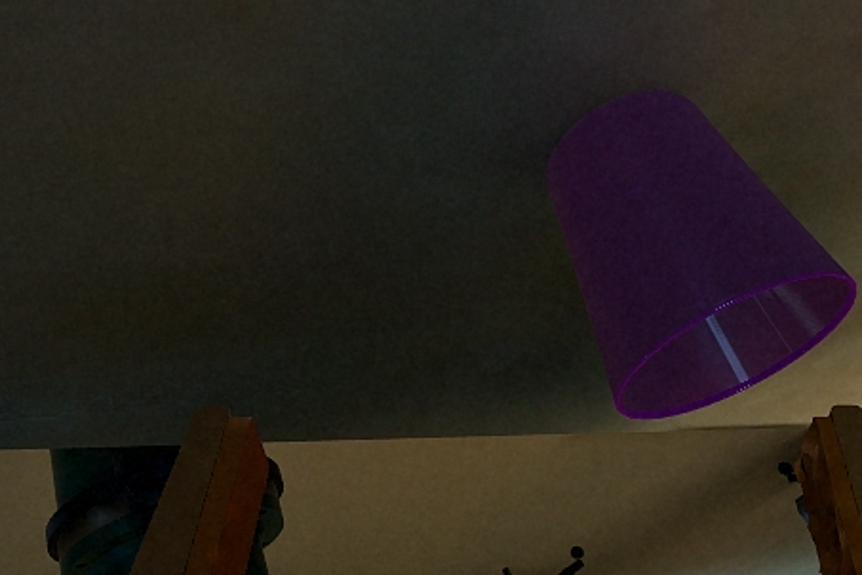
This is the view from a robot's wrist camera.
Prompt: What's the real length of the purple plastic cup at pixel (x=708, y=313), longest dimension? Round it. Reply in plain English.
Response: At its longest, the purple plastic cup at pixel (x=708, y=313) measures roughly 0.10 metres.

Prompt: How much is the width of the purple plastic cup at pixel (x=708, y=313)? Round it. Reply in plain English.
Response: The breadth of the purple plastic cup at pixel (x=708, y=313) is about 0.07 metres.

